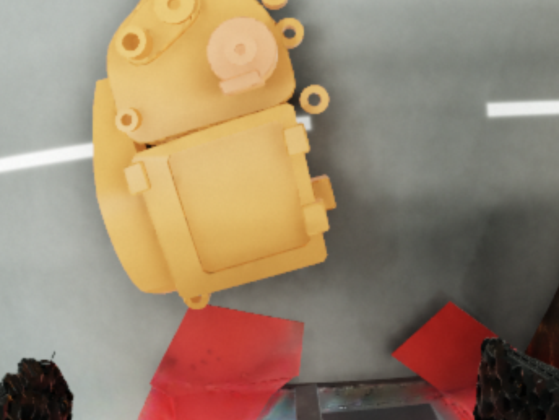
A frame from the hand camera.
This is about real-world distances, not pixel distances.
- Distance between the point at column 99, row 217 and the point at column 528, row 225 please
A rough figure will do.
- 0.16 metres
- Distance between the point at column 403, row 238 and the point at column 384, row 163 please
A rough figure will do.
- 0.03 metres
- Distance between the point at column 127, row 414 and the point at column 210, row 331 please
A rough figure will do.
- 0.06 metres
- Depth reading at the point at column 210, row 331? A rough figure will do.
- 0.17 metres
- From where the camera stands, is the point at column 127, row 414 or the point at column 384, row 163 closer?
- The point at column 384, row 163
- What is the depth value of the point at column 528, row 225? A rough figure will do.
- 0.16 metres
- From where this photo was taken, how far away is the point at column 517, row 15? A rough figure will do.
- 0.14 metres
